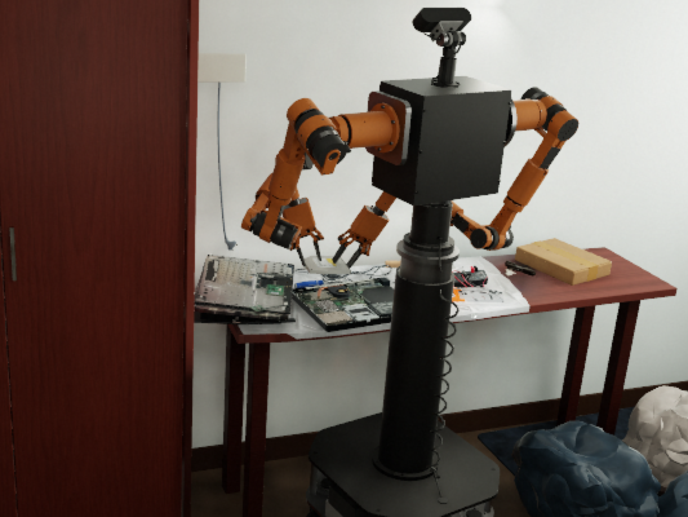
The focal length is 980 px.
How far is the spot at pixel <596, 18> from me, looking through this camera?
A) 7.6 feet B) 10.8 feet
B)
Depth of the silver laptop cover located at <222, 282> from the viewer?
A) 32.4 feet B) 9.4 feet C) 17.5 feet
B)
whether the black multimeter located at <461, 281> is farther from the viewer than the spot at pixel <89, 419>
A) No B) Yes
B)
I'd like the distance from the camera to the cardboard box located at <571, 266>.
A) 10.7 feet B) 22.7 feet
A)
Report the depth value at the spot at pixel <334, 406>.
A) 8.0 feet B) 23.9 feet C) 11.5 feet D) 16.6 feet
C)
